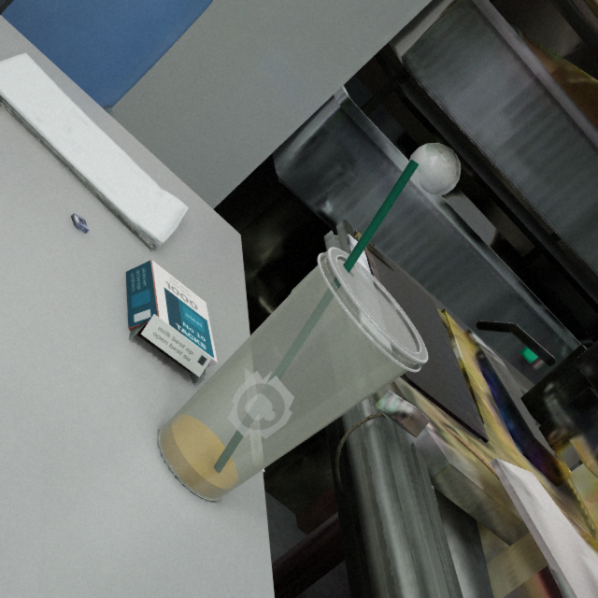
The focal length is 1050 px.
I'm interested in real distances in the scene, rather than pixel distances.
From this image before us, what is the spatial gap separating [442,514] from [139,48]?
66.2 centimetres

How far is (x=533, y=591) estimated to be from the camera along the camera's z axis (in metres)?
0.872

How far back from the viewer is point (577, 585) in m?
0.900

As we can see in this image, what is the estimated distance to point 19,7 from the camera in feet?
4.161

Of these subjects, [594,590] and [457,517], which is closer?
[594,590]

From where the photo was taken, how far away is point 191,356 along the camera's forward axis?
79.1 cm

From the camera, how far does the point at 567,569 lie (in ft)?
2.981

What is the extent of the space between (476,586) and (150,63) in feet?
2.353

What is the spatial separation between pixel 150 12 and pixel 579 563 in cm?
80.2

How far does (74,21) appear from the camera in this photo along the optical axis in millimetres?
1273

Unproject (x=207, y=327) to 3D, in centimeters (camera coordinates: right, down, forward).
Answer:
(-7.3, 2.3, 84.2)

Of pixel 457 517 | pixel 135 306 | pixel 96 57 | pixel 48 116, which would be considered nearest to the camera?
pixel 135 306

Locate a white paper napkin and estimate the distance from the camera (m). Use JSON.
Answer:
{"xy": [91, 154], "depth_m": 0.953}

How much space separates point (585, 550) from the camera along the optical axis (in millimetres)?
1010

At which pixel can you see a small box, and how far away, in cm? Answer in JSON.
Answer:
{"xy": [190, 333], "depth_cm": 80.5}

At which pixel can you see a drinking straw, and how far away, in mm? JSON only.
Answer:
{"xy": [397, 186], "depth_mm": 667}

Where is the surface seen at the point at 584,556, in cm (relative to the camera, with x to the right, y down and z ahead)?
(27.0, 24.4, 99.2)

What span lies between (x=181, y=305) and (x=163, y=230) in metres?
0.145

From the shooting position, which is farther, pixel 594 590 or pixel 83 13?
pixel 83 13

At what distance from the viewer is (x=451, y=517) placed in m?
1.039

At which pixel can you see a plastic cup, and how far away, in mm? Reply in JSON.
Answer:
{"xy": [222, 449], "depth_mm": 669}
